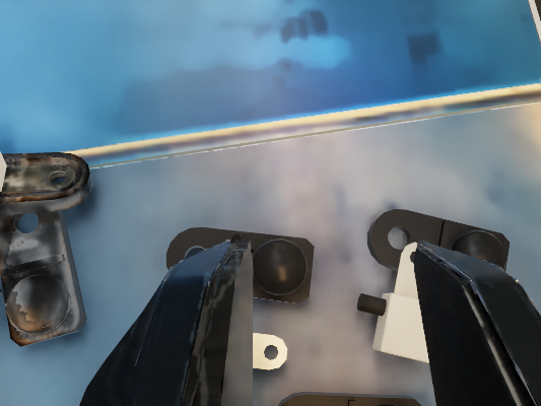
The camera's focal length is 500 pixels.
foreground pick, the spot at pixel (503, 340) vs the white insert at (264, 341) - the spot at pixel (503, 340)
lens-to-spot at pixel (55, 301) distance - 14.0cm
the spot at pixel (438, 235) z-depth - 15.5cm
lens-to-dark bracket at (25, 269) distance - 14.5cm
